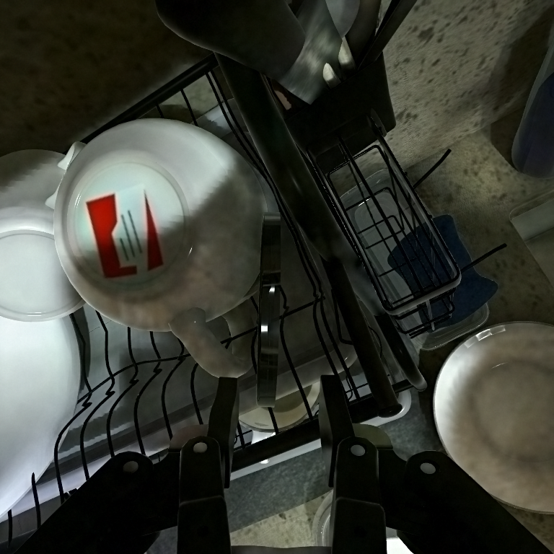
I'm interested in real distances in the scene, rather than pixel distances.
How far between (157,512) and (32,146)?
0.309 m

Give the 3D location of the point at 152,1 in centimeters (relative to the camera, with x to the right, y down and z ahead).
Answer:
(-7.7, -17.1, 26.9)

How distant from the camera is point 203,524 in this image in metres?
0.100

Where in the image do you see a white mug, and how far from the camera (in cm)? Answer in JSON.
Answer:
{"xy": [177, 265], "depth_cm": 20.1}

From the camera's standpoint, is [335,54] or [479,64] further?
[479,64]

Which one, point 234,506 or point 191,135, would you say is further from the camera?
point 234,506

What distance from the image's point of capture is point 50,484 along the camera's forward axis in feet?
1.075

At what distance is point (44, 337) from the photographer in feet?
1.065

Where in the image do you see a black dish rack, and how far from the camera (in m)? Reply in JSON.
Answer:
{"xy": [301, 182], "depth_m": 0.180}

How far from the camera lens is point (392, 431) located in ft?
1.657

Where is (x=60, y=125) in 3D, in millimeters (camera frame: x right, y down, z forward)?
(-163, -114, 325)

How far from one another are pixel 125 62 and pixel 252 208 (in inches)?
6.57

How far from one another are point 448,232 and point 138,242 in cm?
35.0

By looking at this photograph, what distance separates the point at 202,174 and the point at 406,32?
0.877ft

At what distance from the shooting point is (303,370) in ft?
0.912

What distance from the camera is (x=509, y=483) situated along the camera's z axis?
43.2cm

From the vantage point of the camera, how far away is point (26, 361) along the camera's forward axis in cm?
31.8

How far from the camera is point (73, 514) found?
107 millimetres

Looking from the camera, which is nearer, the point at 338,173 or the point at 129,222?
the point at 129,222
